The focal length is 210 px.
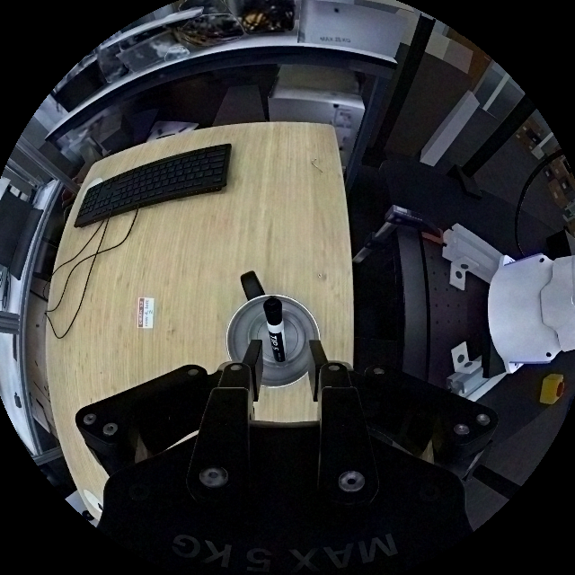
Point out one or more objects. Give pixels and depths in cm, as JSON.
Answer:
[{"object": "black keyboard", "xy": [158, 189], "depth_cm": 33.6}]

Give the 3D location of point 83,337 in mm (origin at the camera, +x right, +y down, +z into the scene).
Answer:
(-441, 108, 296)

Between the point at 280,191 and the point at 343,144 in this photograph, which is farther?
the point at 343,144

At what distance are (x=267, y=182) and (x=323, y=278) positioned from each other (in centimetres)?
20.4

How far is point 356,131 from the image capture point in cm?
61.6

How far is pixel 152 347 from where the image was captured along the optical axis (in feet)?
0.974

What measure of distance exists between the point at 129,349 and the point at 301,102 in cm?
83.7

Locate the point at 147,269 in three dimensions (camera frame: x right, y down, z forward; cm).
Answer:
(-25.2, -3.3, 32.4)

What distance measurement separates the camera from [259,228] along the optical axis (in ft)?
1.106

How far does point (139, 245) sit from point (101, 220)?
17.8 cm

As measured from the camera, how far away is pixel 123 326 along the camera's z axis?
303 mm

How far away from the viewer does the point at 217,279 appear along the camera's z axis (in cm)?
32.0

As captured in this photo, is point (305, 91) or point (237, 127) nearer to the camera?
point (237, 127)

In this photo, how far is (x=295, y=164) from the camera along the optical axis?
366 millimetres

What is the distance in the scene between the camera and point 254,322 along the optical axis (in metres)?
0.293

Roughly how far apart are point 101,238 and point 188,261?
26.7cm

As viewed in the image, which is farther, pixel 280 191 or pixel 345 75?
pixel 345 75

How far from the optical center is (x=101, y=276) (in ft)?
1.057
